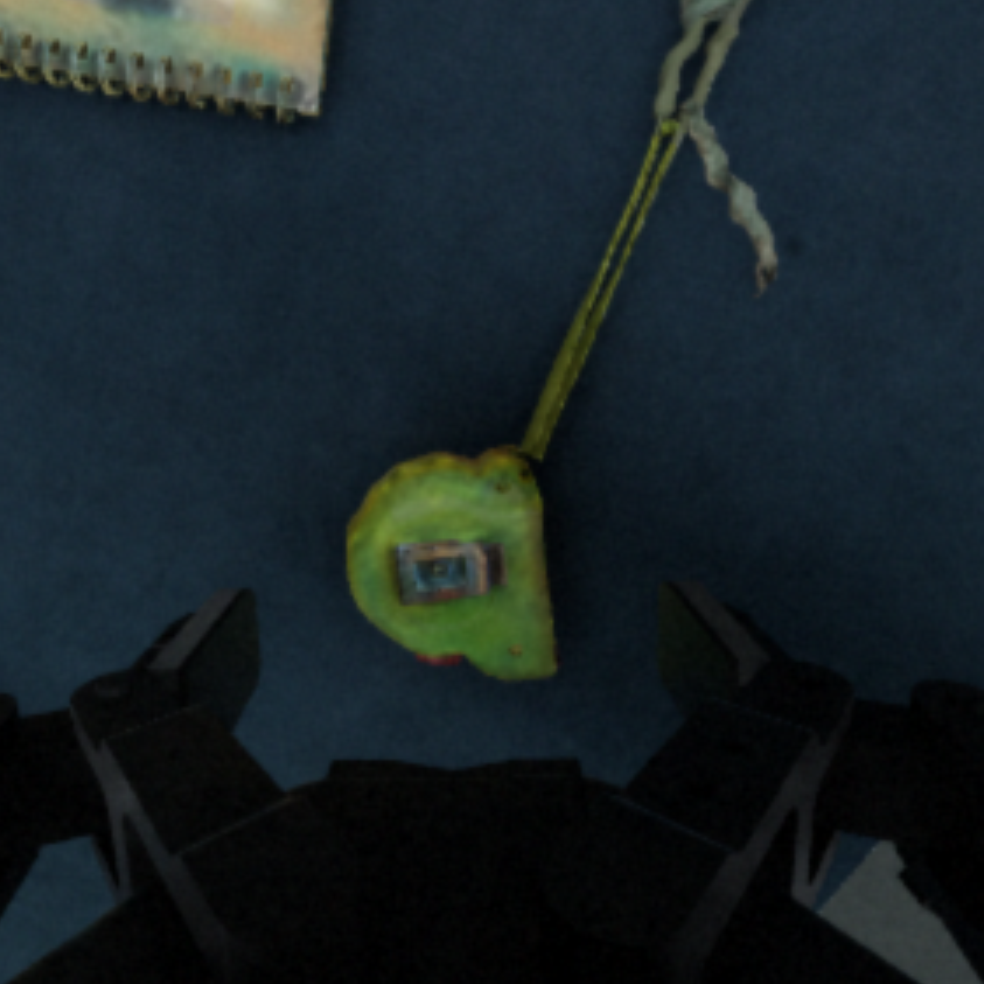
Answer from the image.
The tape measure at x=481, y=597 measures 6.4cm across.
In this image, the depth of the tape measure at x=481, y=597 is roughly 22.2cm.
